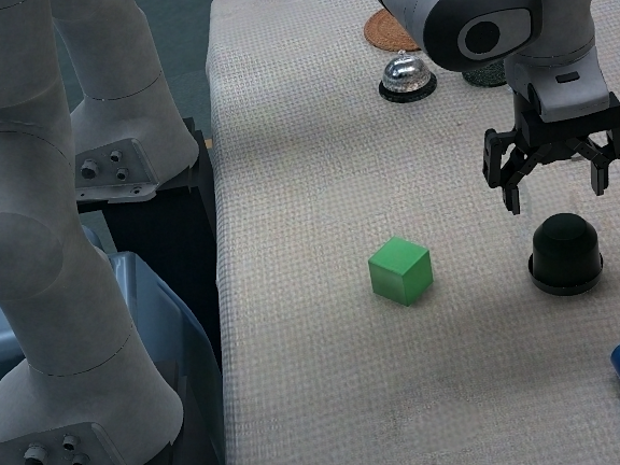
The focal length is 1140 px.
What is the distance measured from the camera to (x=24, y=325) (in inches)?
41.85

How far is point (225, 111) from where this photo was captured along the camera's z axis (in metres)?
1.699

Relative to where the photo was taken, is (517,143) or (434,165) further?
(434,165)

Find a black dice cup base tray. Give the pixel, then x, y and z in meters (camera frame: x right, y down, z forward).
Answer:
(588, 285), at (0.308, 0.059, 1.258)

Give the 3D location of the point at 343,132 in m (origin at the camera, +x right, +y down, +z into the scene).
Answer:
(0.047, -0.139, 1.597)

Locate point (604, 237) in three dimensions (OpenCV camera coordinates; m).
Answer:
(0.344, 0.006, 1.330)

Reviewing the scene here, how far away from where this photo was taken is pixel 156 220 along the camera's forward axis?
5.253 ft

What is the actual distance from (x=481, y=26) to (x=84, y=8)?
53.7 cm

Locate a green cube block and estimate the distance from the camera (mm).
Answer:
(407, 280), 1281 mm

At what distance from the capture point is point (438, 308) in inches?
50.82

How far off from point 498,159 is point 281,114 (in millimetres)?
558

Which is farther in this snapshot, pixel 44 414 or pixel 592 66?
pixel 44 414

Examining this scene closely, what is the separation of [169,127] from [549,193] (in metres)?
0.515

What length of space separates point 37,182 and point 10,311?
16.0 centimetres

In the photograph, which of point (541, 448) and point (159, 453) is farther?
point (159, 453)

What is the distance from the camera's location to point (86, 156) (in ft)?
5.064

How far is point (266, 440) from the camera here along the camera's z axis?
46.75 inches

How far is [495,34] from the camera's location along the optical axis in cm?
101.4

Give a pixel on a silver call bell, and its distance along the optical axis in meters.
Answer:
[400, 82], 1.617 meters

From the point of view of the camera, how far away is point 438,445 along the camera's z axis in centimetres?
114.0
